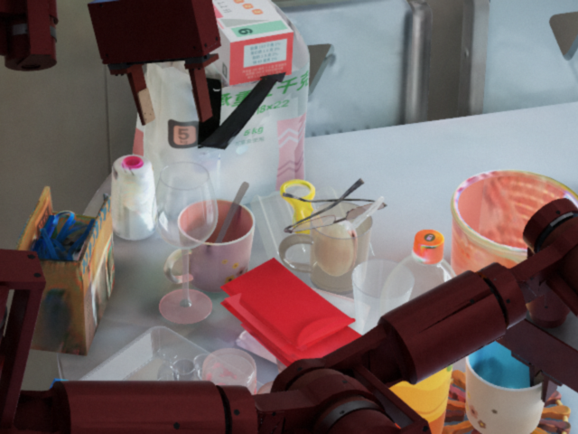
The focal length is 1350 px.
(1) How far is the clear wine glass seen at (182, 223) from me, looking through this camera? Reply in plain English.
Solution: The camera is 1.57 m from the clear wine glass seen at (182, 223).
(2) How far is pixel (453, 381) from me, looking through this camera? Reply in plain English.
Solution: The camera is 1.60 m from pixel (453, 381).
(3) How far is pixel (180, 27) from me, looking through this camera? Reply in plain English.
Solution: The camera is 1.52 m from pixel (180, 27).
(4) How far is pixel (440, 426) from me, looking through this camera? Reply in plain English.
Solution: The camera is 1.50 m from pixel (440, 426).
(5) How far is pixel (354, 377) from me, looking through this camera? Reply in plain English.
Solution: The camera is 1.15 m from pixel (354, 377).
